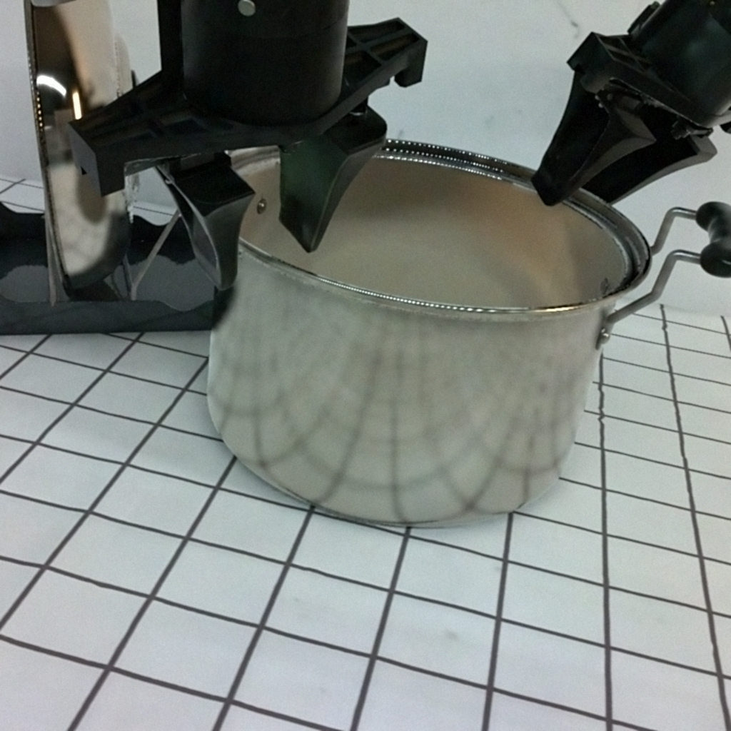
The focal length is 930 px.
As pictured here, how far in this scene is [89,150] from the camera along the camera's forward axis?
0.307 meters

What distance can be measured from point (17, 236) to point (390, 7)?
12.18 inches

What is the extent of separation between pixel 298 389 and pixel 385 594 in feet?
0.322

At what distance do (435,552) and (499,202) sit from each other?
0.745ft

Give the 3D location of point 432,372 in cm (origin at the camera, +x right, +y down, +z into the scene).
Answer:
(2.9, 0.3, 39.8)

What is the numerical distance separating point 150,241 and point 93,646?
15.32 inches

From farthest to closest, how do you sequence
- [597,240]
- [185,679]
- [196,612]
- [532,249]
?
[532,249], [597,240], [196,612], [185,679]

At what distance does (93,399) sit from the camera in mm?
507

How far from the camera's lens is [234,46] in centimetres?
30.2

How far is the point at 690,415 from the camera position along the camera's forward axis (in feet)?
1.915

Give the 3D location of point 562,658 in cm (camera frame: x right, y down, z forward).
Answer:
(8.2, 12.2, 39.0)

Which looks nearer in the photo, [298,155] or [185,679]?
[185,679]

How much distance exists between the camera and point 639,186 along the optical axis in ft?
1.735

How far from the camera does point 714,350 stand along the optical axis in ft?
2.190

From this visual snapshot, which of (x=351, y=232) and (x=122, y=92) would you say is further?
(x=351, y=232)

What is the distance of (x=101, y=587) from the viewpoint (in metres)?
0.388

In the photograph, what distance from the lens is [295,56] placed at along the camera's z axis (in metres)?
0.306

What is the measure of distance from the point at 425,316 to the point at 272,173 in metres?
0.180

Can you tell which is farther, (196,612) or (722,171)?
(722,171)

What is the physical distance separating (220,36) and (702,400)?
42.2 centimetres

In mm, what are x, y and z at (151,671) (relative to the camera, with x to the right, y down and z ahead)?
(-81, 116, 355)

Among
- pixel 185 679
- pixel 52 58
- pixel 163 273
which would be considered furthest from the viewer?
pixel 163 273

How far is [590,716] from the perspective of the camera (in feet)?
1.200
